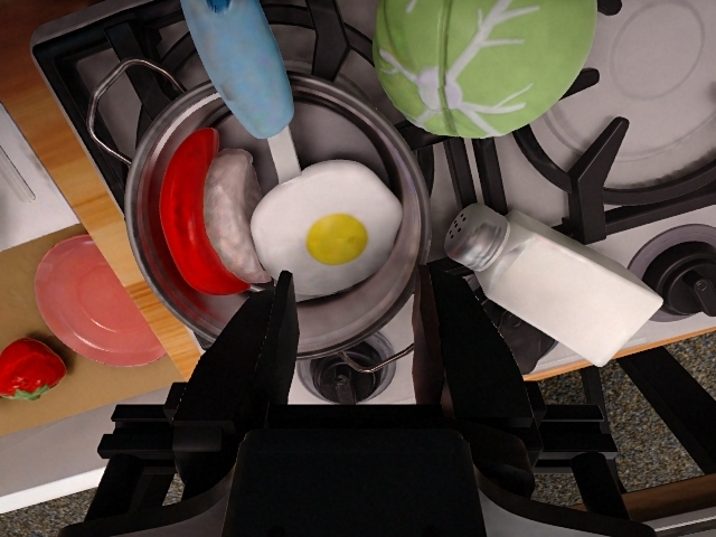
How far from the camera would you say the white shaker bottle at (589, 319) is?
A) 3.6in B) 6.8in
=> B) 6.8in
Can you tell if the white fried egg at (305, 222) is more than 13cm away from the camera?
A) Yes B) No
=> A) Yes
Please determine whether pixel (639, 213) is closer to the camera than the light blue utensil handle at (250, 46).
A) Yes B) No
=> B) No
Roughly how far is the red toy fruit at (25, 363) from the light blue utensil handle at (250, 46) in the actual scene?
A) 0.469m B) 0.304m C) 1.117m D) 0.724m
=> B) 0.304m
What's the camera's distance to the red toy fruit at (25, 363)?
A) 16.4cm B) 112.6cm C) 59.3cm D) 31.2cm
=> D) 31.2cm
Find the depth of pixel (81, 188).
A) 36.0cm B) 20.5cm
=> B) 20.5cm
